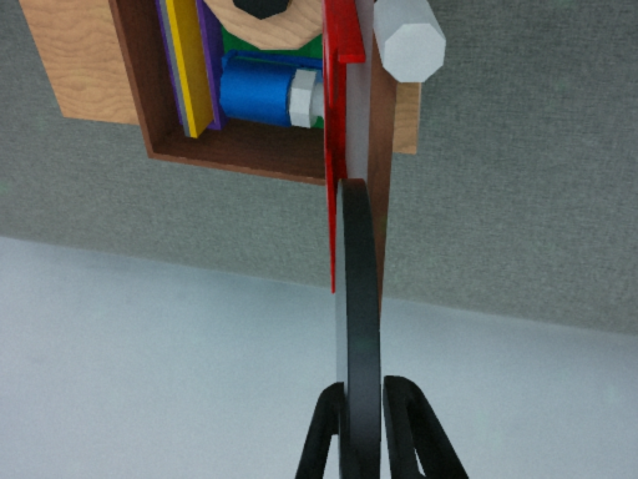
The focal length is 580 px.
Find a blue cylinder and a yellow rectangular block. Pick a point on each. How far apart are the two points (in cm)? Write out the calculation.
Blue cylinder: at (252, 81), depth ≈ 27.7 cm
Yellow rectangular block: at (190, 41), depth ≈ 27.5 cm
Difference across the image ≈ 3.5 cm
Depth difference = 27.7 - 27.5 = 0.2 cm
Total distance = sqrt(difference across the image^2 + depth difference^2) = sqrt(3.5^2 + 0.2^2) = 3.5 cm
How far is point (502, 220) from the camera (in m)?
0.460
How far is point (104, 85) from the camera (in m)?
0.380
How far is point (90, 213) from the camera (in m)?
0.620
